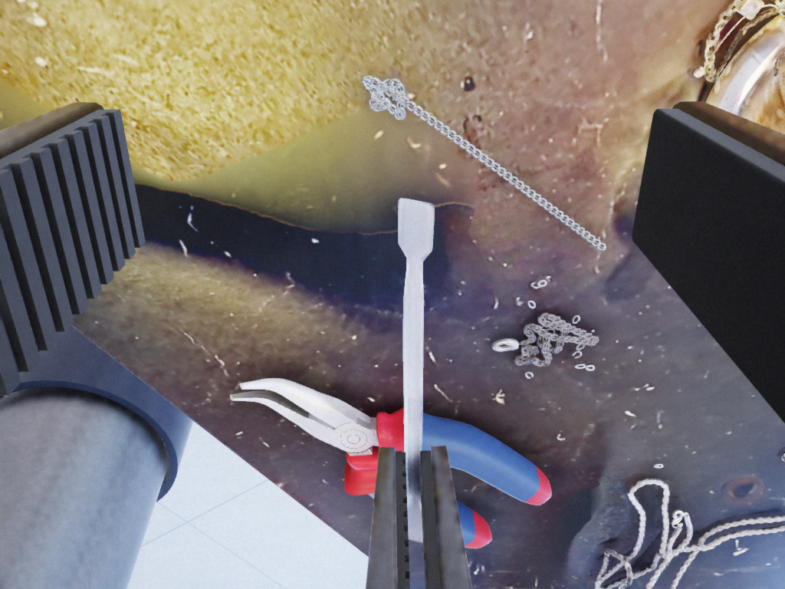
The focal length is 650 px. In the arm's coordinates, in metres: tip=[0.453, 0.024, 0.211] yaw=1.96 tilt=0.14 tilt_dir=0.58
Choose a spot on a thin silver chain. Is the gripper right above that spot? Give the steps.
Thin silver chain: pixel (369, 78)
Going straight down, the gripper lands at: (383, 7)
Offset right in the image ~ -0.004 m
Offset up in the image ~ -0.021 m
Image right, in the arm's axes = (cos(yaw), sin(yaw)) = (cos(1.96), sin(1.96)) = (-0.379, 0.925)
Image up, in the arm's axes = (-sin(yaw), cos(yaw)) = (-0.925, -0.379)
Move = offset right * image right + offset up * image up = -0.004 * (-0.379, 0.925) + (-0.021) * (-0.925, -0.379) = (0.021, 0.004) m
New position = tip + move = (0.453, 0.024) + (0.021, 0.004) = (0.474, 0.028) m
Length of the move = sqrt(0.021**2 + 0.004**2) = 0.021 m
Lined up (within 0.02 m)? 0.021 >= 0.02, so no
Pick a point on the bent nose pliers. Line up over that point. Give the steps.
Bent nose pliers: pixel (309, 415)
Going straight down, the gripper lands at: (383, 7)
Offset right in the image ~ -0.033 m
Offset up in the image ~ -0.160 m
Image right, in the arm's axes = (cos(yaw), sin(yaw)) = (cos(1.96), sin(1.96)) = (-0.379, 0.925)
Image up, in the arm's axes = (-sin(yaw), cos(yaw)) = (-0.925, -0.379)
Move = offset right * image right + offset up * image up = -0.033 * (-0.379, 0.925) + (-0.160) * (-0.925, -0.379) = (0.161, 0.030) m
New position = tip + move = (0.453, 0.024) + (0.161, 0.030) = (0.614, 0.054) m
Length of the move = sqrt(0.161**2 + 0.030**2) = 0.164 m
Lined up to begin with (within 0.02 m)? 0.164 >= 0.02, so no
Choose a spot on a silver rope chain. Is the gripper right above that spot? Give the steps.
Silver rope chain: pixel (665, 551)
Going straight down, the gripper lands at: (383, 7)
Offset right in the image ~ 0.146 m
Offset up in the image ~ -0.265 m
Image right, in the arm's axes = (cos(yaw), sin(yaw)) = (cos(1.96), sin(1.96)) = (-0.379, 0.925)
Image up, in the arm's axes = (-sin(yaw), cos(yaw)) = (-0.925, -0.379)
Move = offset right * image right + offset up * image up = 0.146 * (-0.379, 0.925) + (-0.265) * (-0.925, -0.379) = (0.190, 0.235) m
New position = tip + move = (0.453, 0.024) + (0.190, 0.235) = (0.643, 0.259) m
Length of the move = sqrt(0.190**2 + 0.235**2) = 0.302 m
Lined up (within 0.02 m)? 0.302 >= 0.02, so no
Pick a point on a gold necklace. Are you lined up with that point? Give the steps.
Gold necklace: pixel (744, 8)
Going straight down, the gripper lands at: (383, 7)
Offset right in the image ~ 0.111 m
Offset up in the image ~ 0.000 m
Image right, in the arm's axes = (cos(yaw), sin(yaw)) = (cos(1.96), sin(1.96)) = (-0.379, 0.925)
Image up, in the arm's axes = (-sin(yaw), cos(yaw)) = (-0.925, -0.379)
Move = offset right * image right + offset up * image up = 0.111 * (-0.379, 0.925) + 0.000 * (-0.925, -0.379) = (-0.042, 0.103) m
New position = tip + move = (0.453, 0.024) + (-0.042, 0.103) = (0.411, 0.127) m
Length of the move = sqrt((-0.042)**2 + 0.103**2) = 0.111 m
Lined up (within 0.02 m)? 0.111 >= 0.02, so no
